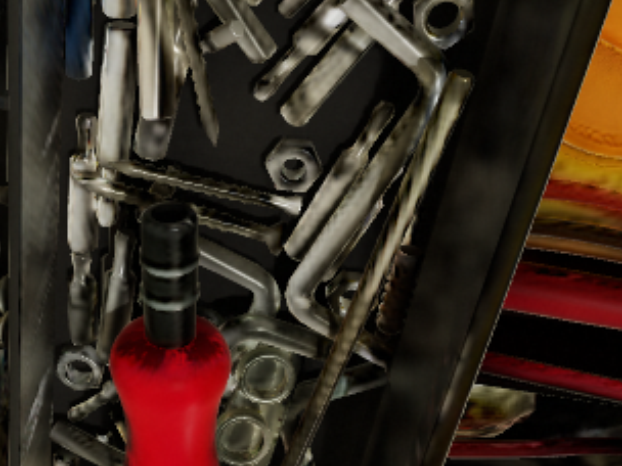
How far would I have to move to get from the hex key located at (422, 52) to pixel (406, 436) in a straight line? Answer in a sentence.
The distance is about 2.0 inches.
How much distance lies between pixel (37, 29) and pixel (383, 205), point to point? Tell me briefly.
Around 2.1 inches.
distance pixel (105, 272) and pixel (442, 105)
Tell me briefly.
Straight line: 2.1 inches.
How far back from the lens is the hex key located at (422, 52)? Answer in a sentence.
The hex key located at (422, 52) sits about 4.2 inches away.
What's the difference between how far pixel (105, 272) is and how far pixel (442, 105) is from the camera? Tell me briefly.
Something like 0.8 inches.
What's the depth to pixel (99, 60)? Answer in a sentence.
The depth is 4.4 inches.
